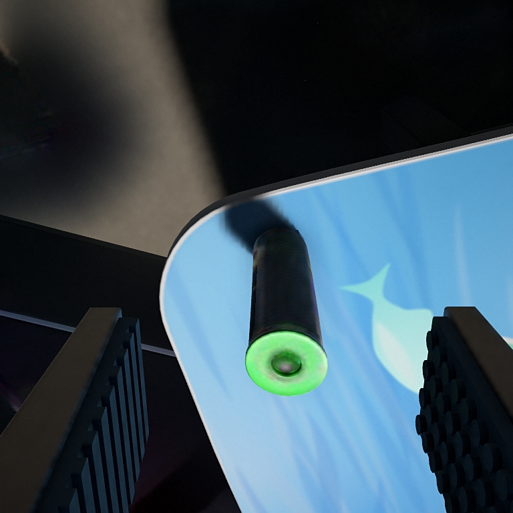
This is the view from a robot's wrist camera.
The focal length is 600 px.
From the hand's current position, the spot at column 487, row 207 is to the right.
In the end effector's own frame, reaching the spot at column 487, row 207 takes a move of 75 mm right, 10 mm down and 114 mm forward.
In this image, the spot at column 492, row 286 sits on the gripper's right.
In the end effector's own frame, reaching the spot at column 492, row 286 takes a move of 81 mm right, 41 mm down and 114 mm forward.
